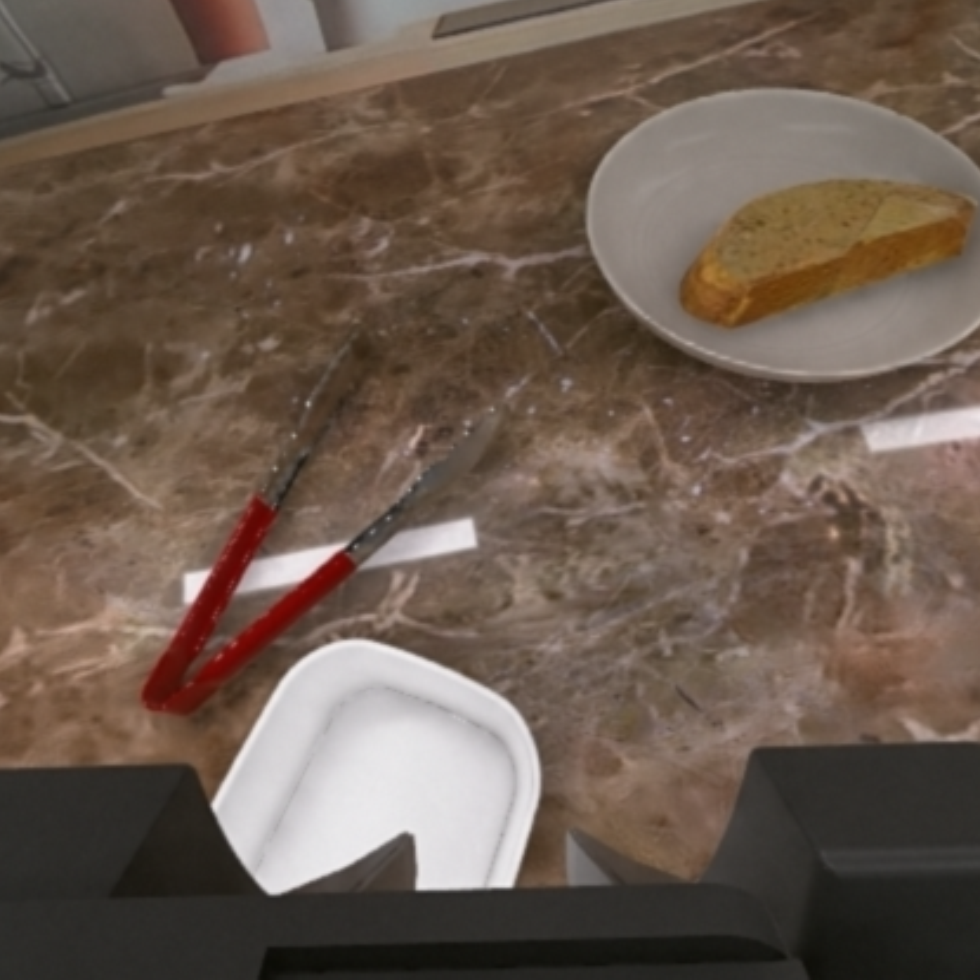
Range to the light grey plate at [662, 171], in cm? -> 46.8cm from the camera.
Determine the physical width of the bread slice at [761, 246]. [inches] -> Best guess: 2.9in.
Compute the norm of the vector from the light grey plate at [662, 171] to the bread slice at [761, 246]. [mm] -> Roughly 116mm in a straight line.
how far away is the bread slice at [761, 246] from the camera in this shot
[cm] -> Somewhere near 39.4cm.
